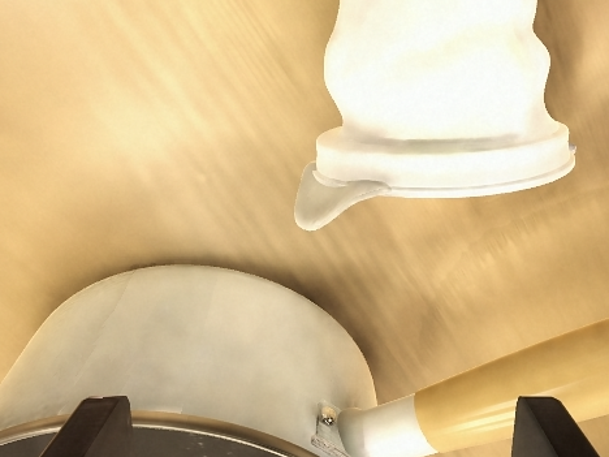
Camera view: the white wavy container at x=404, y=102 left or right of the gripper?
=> My answer: right.
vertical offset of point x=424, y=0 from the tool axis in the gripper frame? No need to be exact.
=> You'd move 0.08 m up.
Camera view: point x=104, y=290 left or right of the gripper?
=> My answer: left.
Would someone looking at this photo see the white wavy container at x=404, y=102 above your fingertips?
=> Yes.
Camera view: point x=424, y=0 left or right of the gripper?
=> My answer: right.
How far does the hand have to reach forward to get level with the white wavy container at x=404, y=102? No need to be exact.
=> 0.04 m in the pointing direction.
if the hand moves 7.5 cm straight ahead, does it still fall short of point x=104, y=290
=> Yes
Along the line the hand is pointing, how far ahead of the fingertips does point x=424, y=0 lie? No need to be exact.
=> Still 0.05 m.
